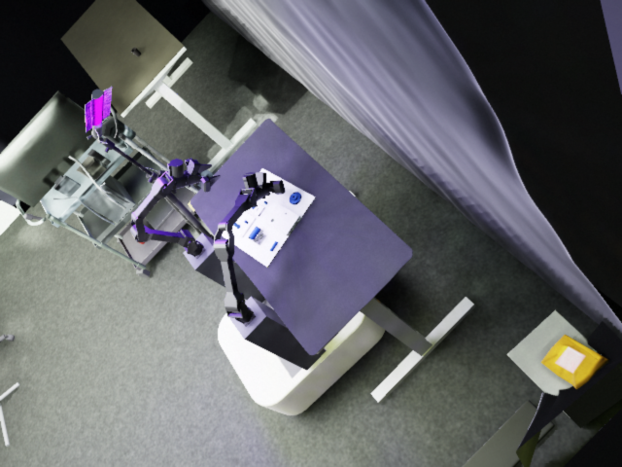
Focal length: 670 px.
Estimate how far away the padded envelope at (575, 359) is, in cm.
259.6
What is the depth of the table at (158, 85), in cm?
470.7
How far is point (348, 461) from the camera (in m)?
3.370
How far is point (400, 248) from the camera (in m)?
2.715
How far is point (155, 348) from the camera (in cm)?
432.1
